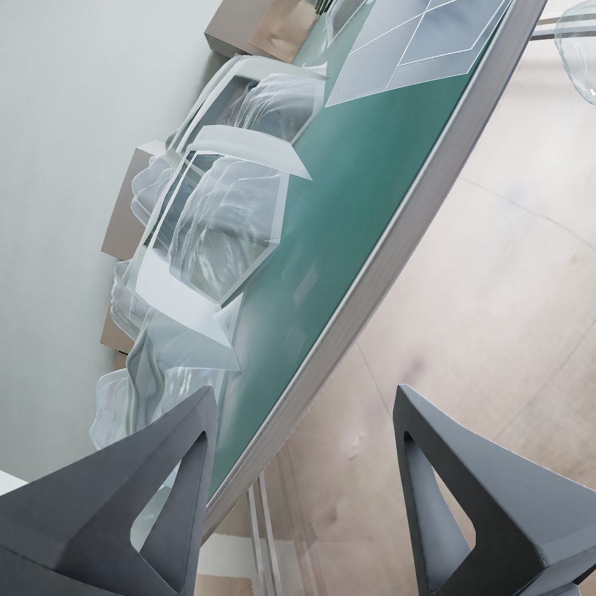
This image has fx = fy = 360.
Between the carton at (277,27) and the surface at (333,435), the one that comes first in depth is the carton at (277,27).
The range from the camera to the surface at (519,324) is 84 cm.
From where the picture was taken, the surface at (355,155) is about 25 cm away.
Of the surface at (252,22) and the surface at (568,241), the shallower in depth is the surface at (568,241).
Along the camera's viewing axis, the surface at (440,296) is 116 cm out.
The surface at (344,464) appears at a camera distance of 131 cm.
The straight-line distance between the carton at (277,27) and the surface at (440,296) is 109 cm.
